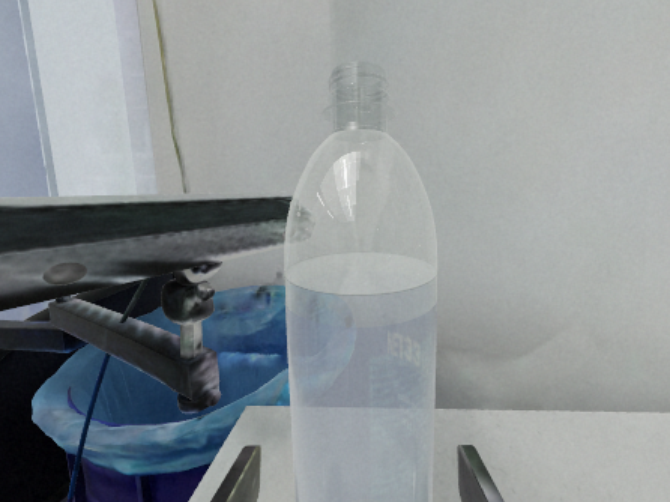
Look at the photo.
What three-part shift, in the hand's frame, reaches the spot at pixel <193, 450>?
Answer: 20.7 centimetres left, 14.8 centimetres down and 20.4 centimetres forward from the fingertips.
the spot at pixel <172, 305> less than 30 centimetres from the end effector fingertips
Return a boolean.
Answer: true
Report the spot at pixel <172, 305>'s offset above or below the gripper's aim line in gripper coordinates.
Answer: In the gripper's own frame, the vertical correction needed to align with the spot at pixel <172, 305> is 5.8 centimetres up.
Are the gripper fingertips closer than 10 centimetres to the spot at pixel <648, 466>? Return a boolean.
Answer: false
